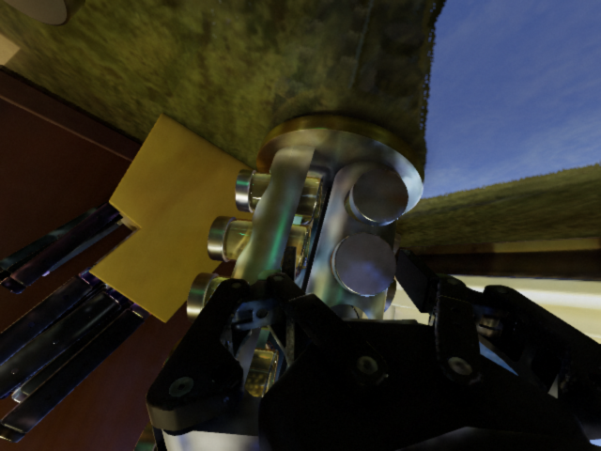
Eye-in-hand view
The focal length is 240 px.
Measured in 3D, the distance from the knife at pixel <23, 361> to the jar at pixel <233, 241> is 19.6 centimetres.
Comparing the spot at pixel <442, 303> with the jar at pixel <233, 241>, the nearer to the camera is the spot at pixel <442, 303>.
Between the knife at pixel <23, 361> and the spot at pixel <592, 256>, the more distant from the lens is the spot at pixel <592, 256>.
The camera sees the spot at pixel <512, 64> at a depth of 15.1 centimetres.
Seen from the camera, the spot at pixel <2, 222> lies at a depth of 27.2 centimetres.
The range offset of the spot at pixel <486, 182> beyond the spot at pixel <380, 128> is 4.3 centimetres.
